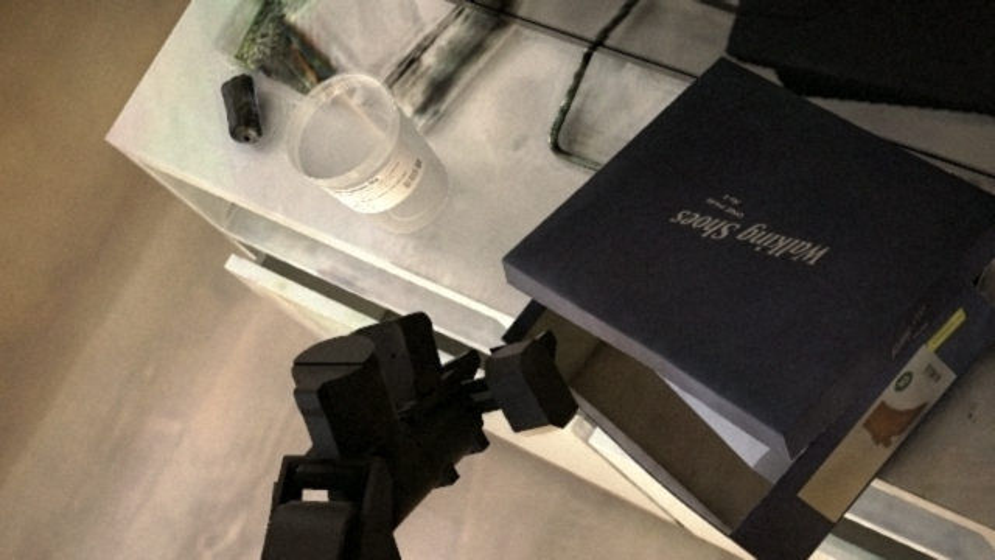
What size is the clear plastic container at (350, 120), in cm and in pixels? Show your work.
Real size ≈ 16.4 cm
Opposite edges: (312, 90), (413, 231)
Apparent size = √((413 − 312)² + (231 − 90)²) = 173 px
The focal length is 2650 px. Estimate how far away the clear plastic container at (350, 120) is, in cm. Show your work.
Depth = focal length × real size ÷ apparent size = 2650 × 16.4 ÷ 173 = 251.2 cm
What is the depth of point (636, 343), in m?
2.08
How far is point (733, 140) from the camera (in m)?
2.19
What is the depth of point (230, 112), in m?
2.64
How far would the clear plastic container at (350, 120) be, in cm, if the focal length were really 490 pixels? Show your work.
Depth = focal length × real size ÷ apparent size = 490 × 16.4 ÷ 173 = 46.5 cm
